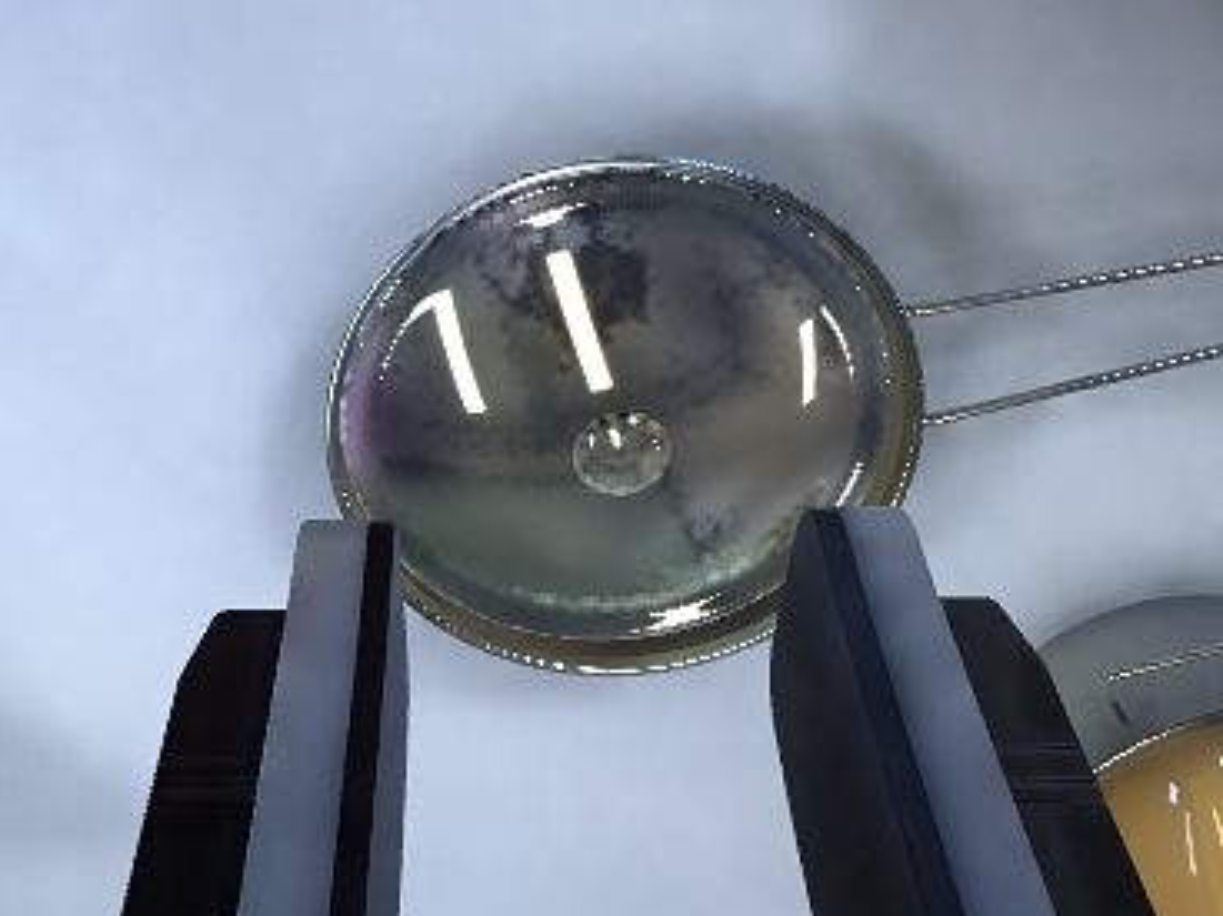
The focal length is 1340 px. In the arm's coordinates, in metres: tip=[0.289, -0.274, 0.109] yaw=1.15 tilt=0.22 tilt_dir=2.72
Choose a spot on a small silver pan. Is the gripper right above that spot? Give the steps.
Small silver pan: pixel (911, 408)
Where the gripper would land: (529, 75)
Error right in the picture ≈ 0.063 m
Error up in the picture ≈ -0.048 m
Picture right, in the arm's axes = (cos(yaw), sin(yaw)) = (cos(1.15), sin(1.15)) = (0.408, 0.913)
Picture up, in the arm's axes = (-sin(yaw), cos(yaw)) = (-0.913, 0.408)
Move = error right × picture right + error up × picture up = 0.063 × (0.408, 0.913) + (-0.048) × (-0.913, 0.408) = (0.070, 0.038) m
Goal = tip + move = (0.289, -0.274) + (0.070, 0.038) = (0.359, -0.236) m
Length of the move = √(0.070² + 0.038²) = 0.080 m
Lined up (within 0.02 m)? 0.080 ≥ 0.02, so no
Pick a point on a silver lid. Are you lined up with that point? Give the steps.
Silver lid: pixel (588, 338)
Where the gripper would land: (529, 75)
Error right in the picture ≈ 0.009 m
Error up in the picture ≈ -0.031 m
Picture right, in the arm's axes = (cos(yaw), sin(yaw)) = (cos(1.15), sin(1.15)) = (0.408, 0.913)
Picture up, in the arm's axes = (-sin(yaw), cos(yaw)) = (-0.913, 0.408)
Move = error right × picture right + error up × picture up = 0.009 × (0.408, 0.913) + (-0.031) × (-0.913, 0.408) = (0.032, -0.004) m
Goal = tip + move = (0.289, -0.274) + (0.032, -0.004) = (0.321, -0.278) m
Length of the move = √(0.032² + (-0.004)²) = 0.032 m
Lined up (within 0.02 m)? 0.032 ≥ 0.02, so no
